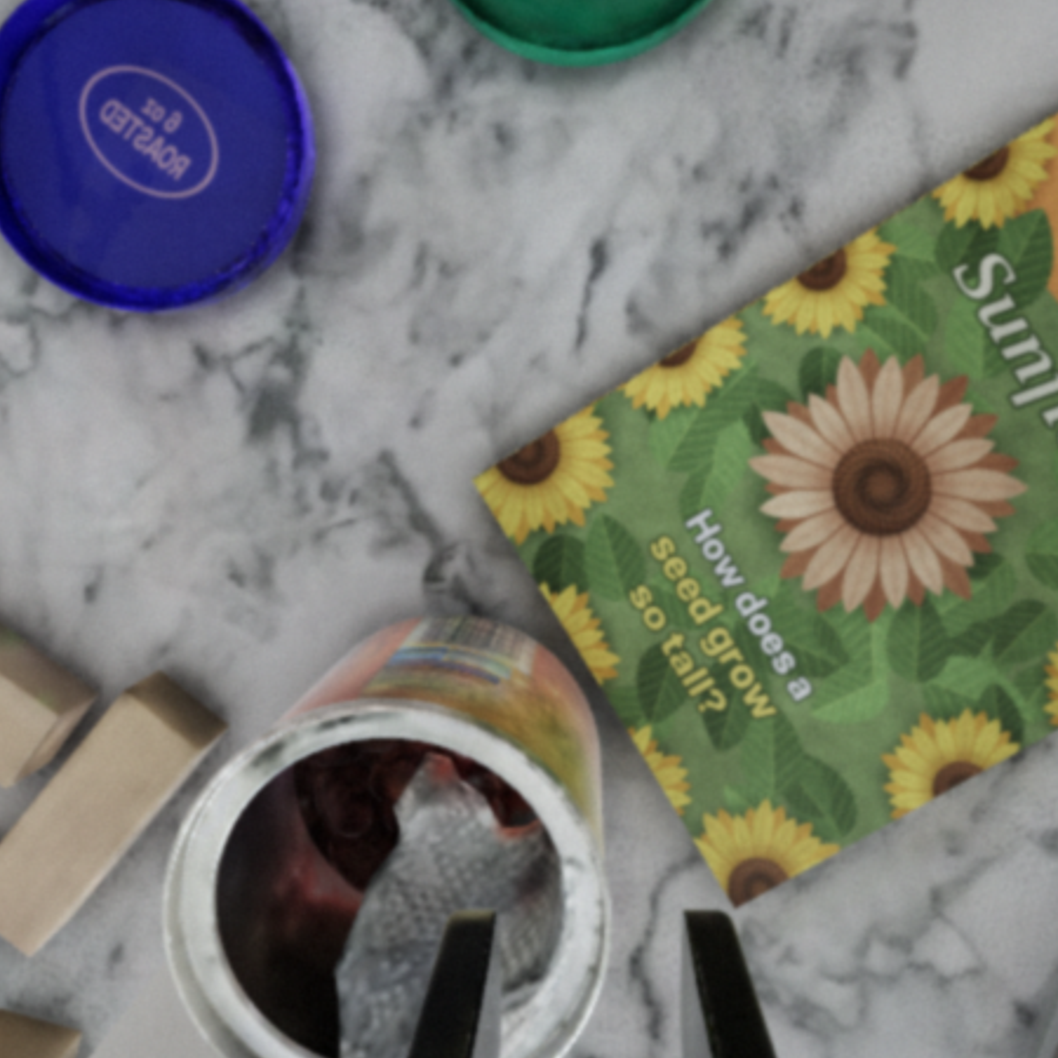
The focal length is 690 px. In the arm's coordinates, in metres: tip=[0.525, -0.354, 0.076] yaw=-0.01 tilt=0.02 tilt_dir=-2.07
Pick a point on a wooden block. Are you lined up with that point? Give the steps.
Wooden block: pixel (64, 864)
Going straight down, the gripper lands at: (588, 839)
Offset right in the image ≈ -0.138 m
Offset up in the image ≈ -0.038 m
Image right, in the arm's axes = (cos(yaw), sin(yaw)) = (cos(-0.01), sin(-0.01)) = (1.000, -0.010)
Image up, in the arm's axes = (-sin(yaw), cos(yaw)) = (0.010, 1.000)
Move = offset right × image right + offset up × image up = -0.138 × (1.000, -0.010) + (-0.038) × (0.010, 1.000) = (-0.138, -0.037) m
Target = tip + move = (0.525, -0.354) + (-0.138, -0.037) = (0.387, -0.391) m
Length of the move = √((-0.138)² + (-0.037)²) = 0.143 m
Lined up (within 0.02 m)? 0.143 ≥ 0.02, so no
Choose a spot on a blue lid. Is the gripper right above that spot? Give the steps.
Blue lid: pixel (114, 144)
Going straight down, the gripper lands at: (588, 839)
Offset right in the image ≈ -0.122 m
Offset up in the image ≈ 0.149 m
Image right, in the arm's axes = (cos(yaw), sin(yaw)) = (cos(-0.01), sin(-0.01)) = (1.000, -0.010)
Image up, in the arm's axes = (-sin(yaw), cos(yaw)) = (0.010, 1.000)
Move = offset right × image right + offset up × image up = -0.122 × (1.000, -0.010) + 0.149 × (0.010, 1.000) = (-0.121, 0.150) m
Target = tip + move = (0.525, -0.354) + (-0.121, 0.150) = (0.404, -0.204) m
Length of the move = √((-0.121)² + 0.150²) = 0.193 m
Lined up (within 0.02 m)? 0.193 ≥ 0.02, so no
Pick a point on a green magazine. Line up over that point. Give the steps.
Green magazine: pixel (805, 492)
Going straight down, the gripper lands at: (588, 839)
Offset right in the image ≈ 0.055 m
Offset up in the image ≈ 0.060 m
Image right, in the arm's axes = (cos(yaw), sin(yaw)) = (cos(-0.01), sin(-0.01)) = (1.000, -0.010)
Image up, in the arm's axes = (-sin(yaw), cos(yaw)) = (0.010, 1.000)
Move = offset right × image right + offset up × image up = 0.055 × (1.000, -0.010) + 0.060 × (0.010, 1.000) = (0.056, 0.059) m
Target = tip + move = (0.525, -0.354) + (0.056, 0.059) = (0.581, -0.295) m
Length of the move = √(0.056² + 0.059²) = 0.081 m
Lined up before the move (within 0.02 m)? 0.081 ≥ 0.02, so no
